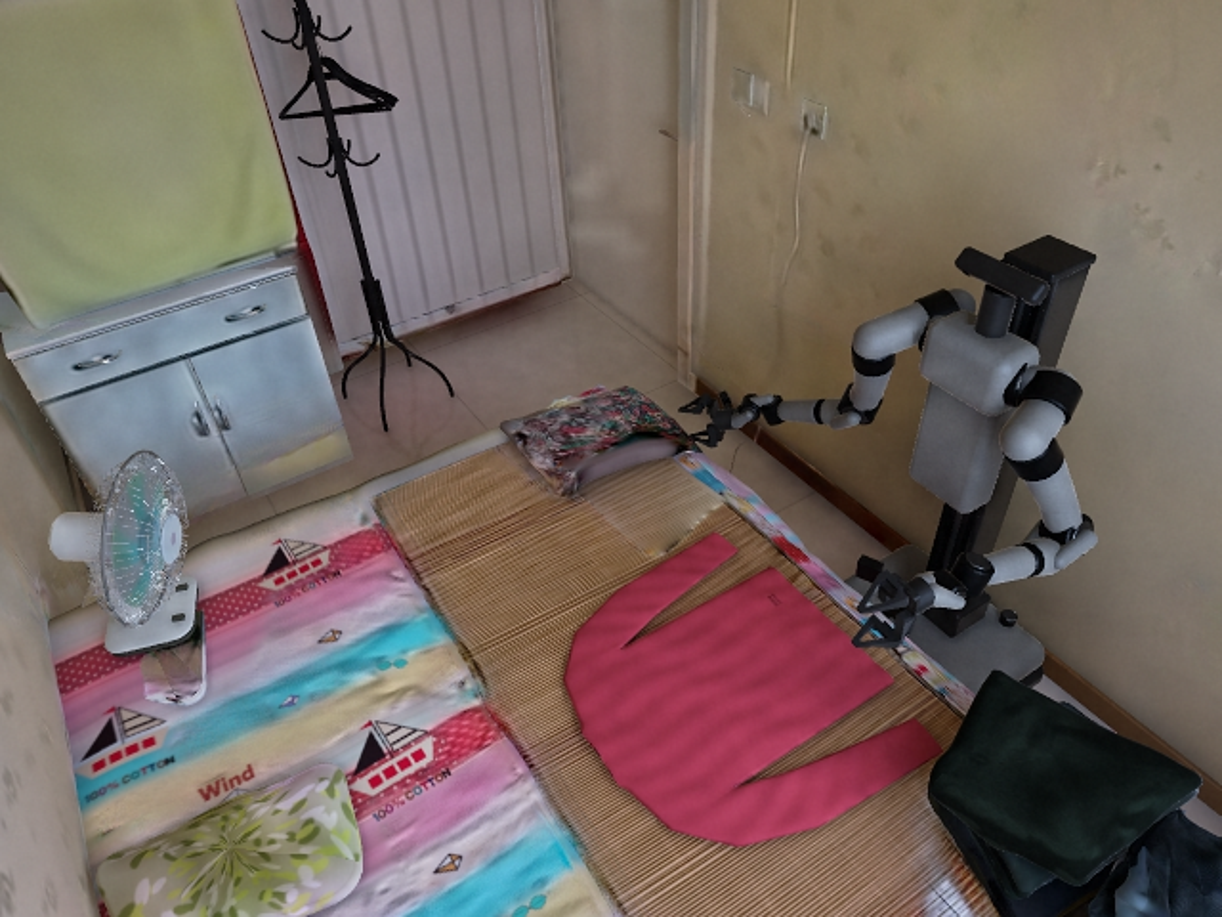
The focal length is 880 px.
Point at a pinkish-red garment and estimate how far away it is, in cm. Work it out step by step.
Position in the image: (722, 715)
Edge pixels: (643, 573), (821, 825)
Size in pixels = sqrt((821 - 643)^2 + (825 - 573)^2) = 309 px
True size ≈ 65.2 cm
Depth = focal length * true size / size in pixels = 880 * 65.2 / 309 = 185.7 cm
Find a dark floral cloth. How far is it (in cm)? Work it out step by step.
Position in the image: (579, 457)
Edge pixels: (527, 460), (666, 412)
Size in pixels = sqrt((666 - 527)^2 + (460 - 412)^2) = 147 px
True size ≈ 41.4 cm
Depth = focal length * true size / size in pixels = 880 * 41.4 / 147 = 247.8 cm
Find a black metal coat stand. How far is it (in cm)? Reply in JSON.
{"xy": [375, 314], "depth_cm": 321.1}
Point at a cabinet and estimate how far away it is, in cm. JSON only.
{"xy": [35, 341], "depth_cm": 242.7}
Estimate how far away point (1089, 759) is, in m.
1.408
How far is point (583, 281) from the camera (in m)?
4.104
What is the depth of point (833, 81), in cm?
223.2
